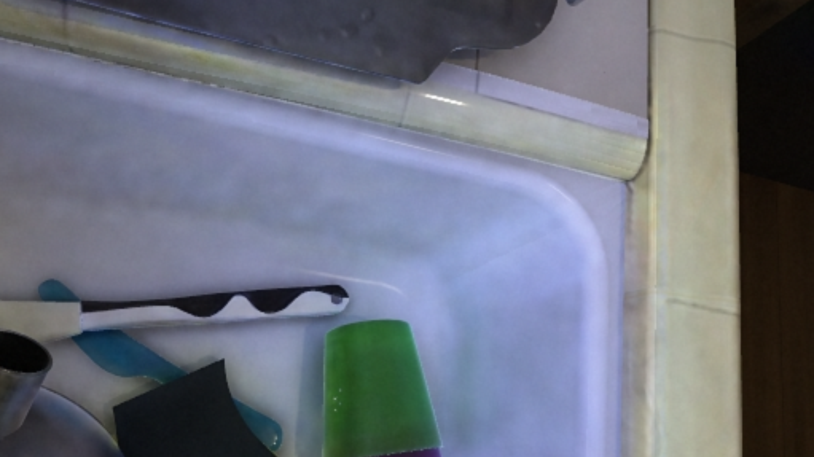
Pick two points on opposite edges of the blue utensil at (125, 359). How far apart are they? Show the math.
True size: about 2.4 cm
Endpoints: (116, 375), (138, 341)
Size in pixels = sqrt((138 - 116)^2 + (375 - 341)^2) = 40 px
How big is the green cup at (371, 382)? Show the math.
True size: about 8.3 cm
Endpoints: (362, 321), (382, 455)
Size in pixels = sqrt((382 - 362)^2 + (455 - 321)^2) = 135 px
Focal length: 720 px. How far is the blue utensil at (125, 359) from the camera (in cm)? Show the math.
Depth = focal length * true size / size in pixels = 720 * 2.4 / 40 = 43.2 cm
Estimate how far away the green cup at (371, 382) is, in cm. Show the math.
Depth = focal length * true size / size in pixels = 720 * 8.3 / 135 = 44.3 cm
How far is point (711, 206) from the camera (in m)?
0.409
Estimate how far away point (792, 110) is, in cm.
141.2
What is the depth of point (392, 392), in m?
0.439
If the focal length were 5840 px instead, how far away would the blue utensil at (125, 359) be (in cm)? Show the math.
Depth = focal length * true size / size in pixels = 5840 * 2.4 / 40 = 350.4 cm
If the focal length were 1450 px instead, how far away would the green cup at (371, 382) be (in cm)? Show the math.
Depth = focal length * true size / size in pixels = 1450 * 8.3 / 135 = 89.1 cm
